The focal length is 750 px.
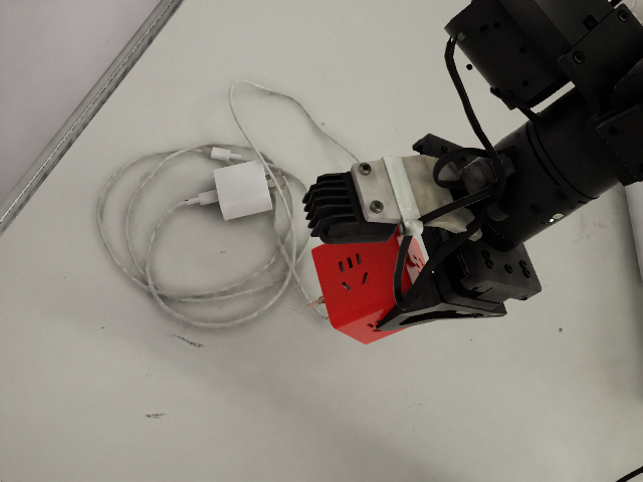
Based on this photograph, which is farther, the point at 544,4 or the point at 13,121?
the point at 13,121

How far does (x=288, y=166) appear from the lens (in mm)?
675

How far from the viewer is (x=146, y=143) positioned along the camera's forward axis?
0.679 meters

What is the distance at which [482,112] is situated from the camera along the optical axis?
0.712 meters

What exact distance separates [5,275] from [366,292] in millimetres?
320

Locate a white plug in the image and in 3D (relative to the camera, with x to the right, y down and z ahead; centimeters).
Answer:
(235, 187), at (-7.2, -4.5, 63.0)

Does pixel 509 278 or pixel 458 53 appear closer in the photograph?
pixel 509 278

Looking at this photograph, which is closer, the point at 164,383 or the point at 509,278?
the point at 509,278

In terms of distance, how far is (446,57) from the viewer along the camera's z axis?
1.276 ft

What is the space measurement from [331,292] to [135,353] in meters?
0.194

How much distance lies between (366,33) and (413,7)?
61 millimetres

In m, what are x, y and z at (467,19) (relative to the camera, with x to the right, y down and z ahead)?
(0.075, -0.113, 0.385)

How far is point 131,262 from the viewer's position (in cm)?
62.7

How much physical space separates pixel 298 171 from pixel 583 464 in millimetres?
335

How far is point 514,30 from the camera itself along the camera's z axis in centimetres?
37.8

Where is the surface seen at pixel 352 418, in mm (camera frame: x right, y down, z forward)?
(24, 136, 579)

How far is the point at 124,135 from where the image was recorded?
682 millimetres

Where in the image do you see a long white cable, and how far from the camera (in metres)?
(281, 248), 0.630 metres

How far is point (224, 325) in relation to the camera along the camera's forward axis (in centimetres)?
59.6
